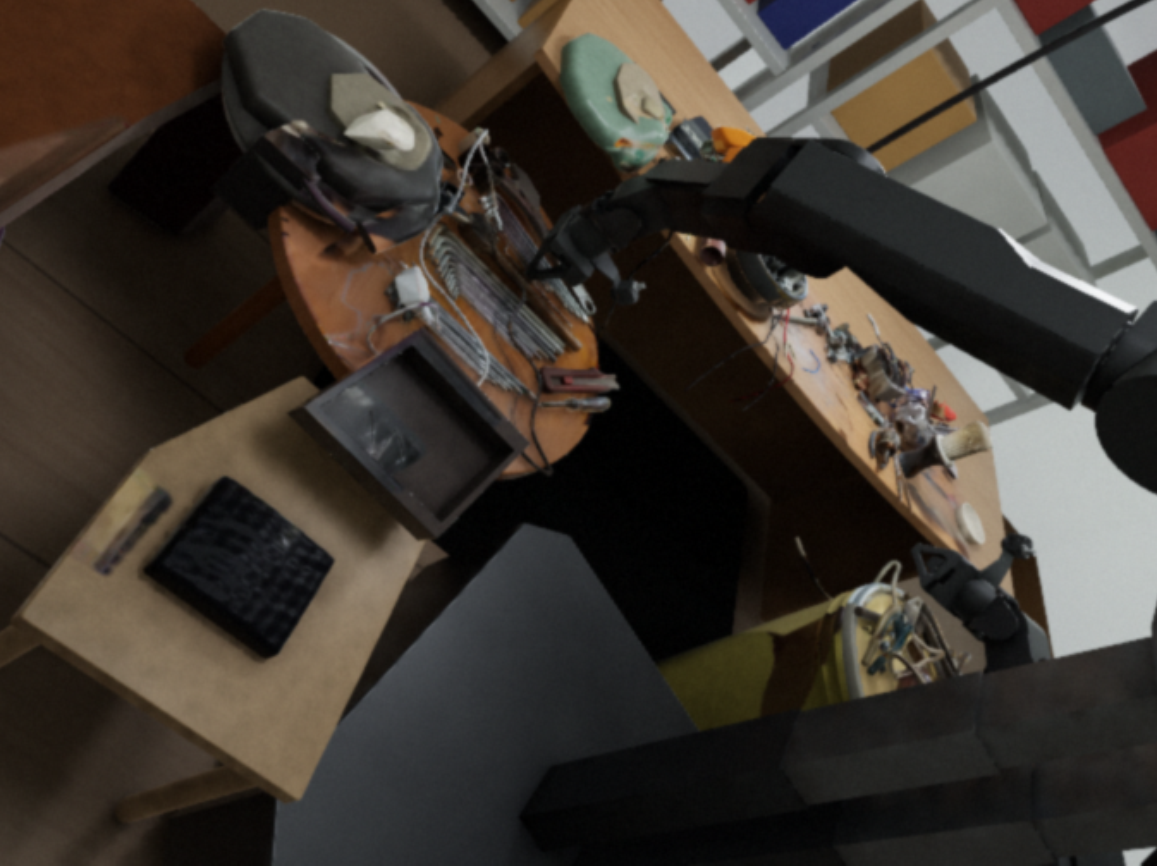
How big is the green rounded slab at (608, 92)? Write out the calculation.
Actual size: about 18.5 cm
Endpoints: (566, 43), (658, 151)
Size in pixels = sqrt((658 - 566)^2 + (151 - 43)^2) = 142 px
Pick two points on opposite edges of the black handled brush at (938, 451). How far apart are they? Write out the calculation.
Actual size: about 14.6 cm
Endpoints: (900, 466), (990, 433)
Size in pixels = sqrt((990 - 900)^2 + (466 - 433)^2) = 96 px
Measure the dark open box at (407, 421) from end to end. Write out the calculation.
Actual size: about 18.1 cm
Endpoints: (354, 368), (480, 494)
Size in pixels = sqrt((480 - 354)^2 + (494 - 368)^2) = 178 px
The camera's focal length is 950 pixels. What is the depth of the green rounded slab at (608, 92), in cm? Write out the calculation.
Distance = focal length * actual size / size in pixels = 950 * 18.5 / 142 = 123.8 cm
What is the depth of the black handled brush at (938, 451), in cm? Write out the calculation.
Distance = focal length * actual size / size in pixels = 950 * 14.6 / 96 = 144.5 cm
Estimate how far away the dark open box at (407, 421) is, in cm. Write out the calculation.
Distance = focal length * actual size / size in pixels = 950 * 18.1 / 178 = 96.6 cm
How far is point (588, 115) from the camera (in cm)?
122.4
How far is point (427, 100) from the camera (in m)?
1.936
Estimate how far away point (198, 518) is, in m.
0.811
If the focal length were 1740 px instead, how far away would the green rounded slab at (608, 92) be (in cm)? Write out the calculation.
Distance = focal length * actual size / size in pixels = 1740 * 18.5 / 142 = 226.7 cm
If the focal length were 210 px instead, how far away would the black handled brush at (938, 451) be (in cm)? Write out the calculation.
Distance = focal length * actual size / size in pixels = 210 * 14.6 / 96 = 31.9 cm
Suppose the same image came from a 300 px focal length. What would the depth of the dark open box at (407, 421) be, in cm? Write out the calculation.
Distance = focal length * actual size / size in pixels = 300 * 18.1 / 178 = 30.5 cm
